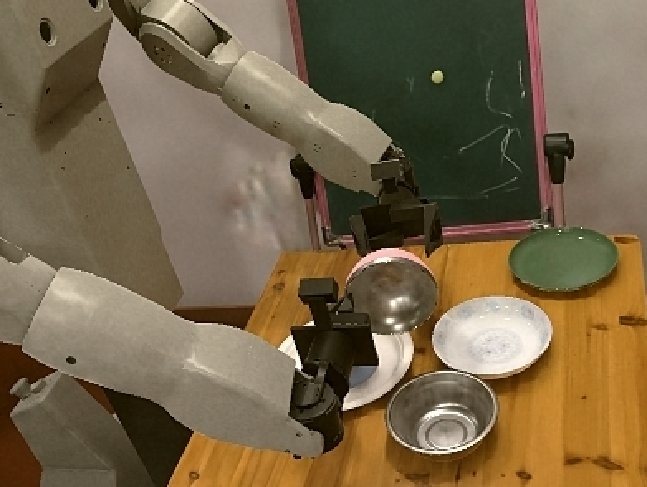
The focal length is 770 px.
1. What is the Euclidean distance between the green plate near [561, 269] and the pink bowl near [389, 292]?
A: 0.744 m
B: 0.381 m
B: 0.381 m
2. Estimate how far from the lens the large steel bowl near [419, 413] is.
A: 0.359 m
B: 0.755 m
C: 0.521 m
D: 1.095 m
D: 1.095 m
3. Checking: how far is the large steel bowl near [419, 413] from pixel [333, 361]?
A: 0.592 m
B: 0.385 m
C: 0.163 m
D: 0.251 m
D: 0.251 m
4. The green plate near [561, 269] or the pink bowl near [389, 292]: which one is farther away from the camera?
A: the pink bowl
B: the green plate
B: the green plate
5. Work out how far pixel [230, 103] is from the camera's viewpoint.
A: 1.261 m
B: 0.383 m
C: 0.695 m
A: 1.261 m
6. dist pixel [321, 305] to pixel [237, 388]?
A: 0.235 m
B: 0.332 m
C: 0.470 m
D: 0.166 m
D: 0.166 m
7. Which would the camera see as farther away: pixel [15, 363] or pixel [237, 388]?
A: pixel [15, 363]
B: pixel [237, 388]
A: pixel [15, 363]
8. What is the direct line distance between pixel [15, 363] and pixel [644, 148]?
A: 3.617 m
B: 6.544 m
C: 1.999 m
C: 1.999 m
